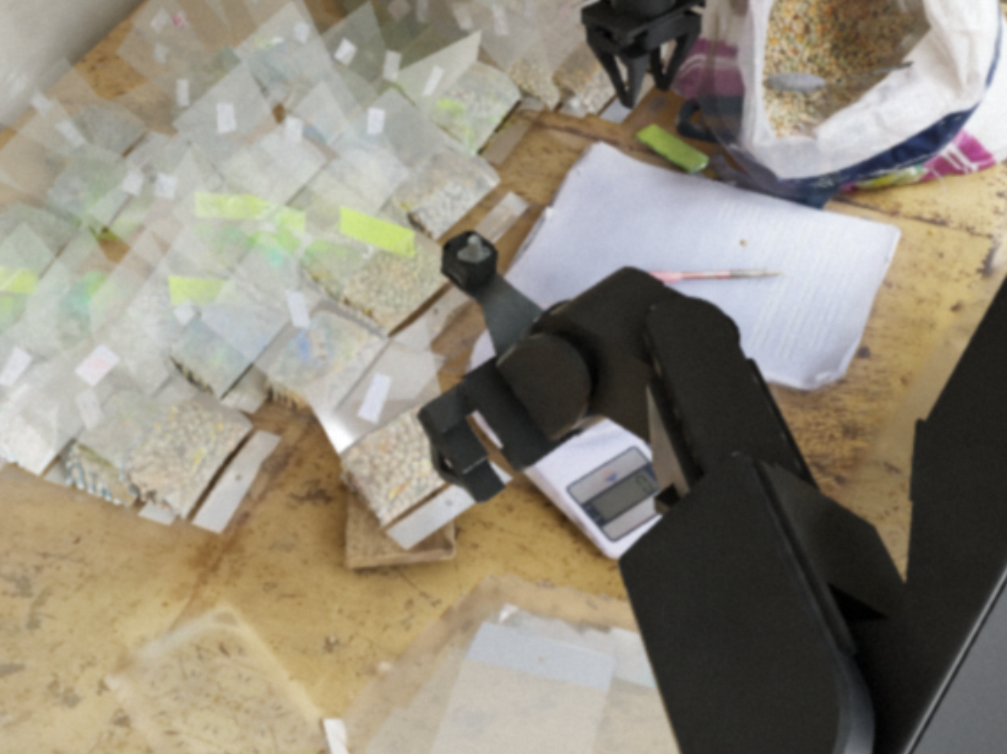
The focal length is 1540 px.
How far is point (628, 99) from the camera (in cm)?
144.2
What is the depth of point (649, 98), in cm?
153.7
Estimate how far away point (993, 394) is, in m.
0.597
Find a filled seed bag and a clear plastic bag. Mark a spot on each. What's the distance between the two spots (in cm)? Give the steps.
Filled seed bag: pixel (168, 444), depth ≈ 115.8 cm
Clear plastic bag: pixel (525, 735), depth ≈ 97.5 cm
Offset across the image ≈ 31.3 cm
Depth offset = 115.8 − 97.5 = 18.3 cm
Total distance = √(offset across the image² + depth offset²) = √(31.3² + 18.3²) = 36.3 cm
